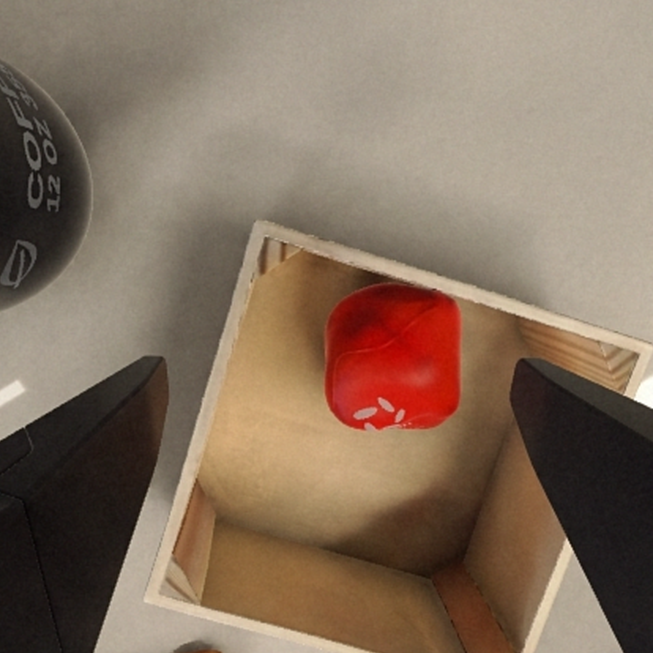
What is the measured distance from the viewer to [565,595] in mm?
269

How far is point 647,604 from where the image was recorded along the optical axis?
0.081 metres

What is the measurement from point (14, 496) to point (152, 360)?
0.151ft

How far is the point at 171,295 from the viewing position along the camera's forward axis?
0.752ft

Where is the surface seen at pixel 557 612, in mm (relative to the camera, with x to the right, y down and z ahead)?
(105, 132, 270)

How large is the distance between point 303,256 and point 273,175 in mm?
36

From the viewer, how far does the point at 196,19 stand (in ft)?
0.701

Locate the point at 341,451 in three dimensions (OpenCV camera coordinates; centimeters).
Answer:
(0.5, 5.4, 24.2)

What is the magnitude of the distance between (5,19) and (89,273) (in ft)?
0.343

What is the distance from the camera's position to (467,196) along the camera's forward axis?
0.774 ft

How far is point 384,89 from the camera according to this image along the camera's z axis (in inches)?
8.88

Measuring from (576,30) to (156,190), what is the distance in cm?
18.2

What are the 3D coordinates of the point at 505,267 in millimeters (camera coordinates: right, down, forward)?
(74, -26, 242)

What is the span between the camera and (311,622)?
0.196 meters

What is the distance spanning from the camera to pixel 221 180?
22.4cm

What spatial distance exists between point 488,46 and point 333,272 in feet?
0.362

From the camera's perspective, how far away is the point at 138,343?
23.1 cm
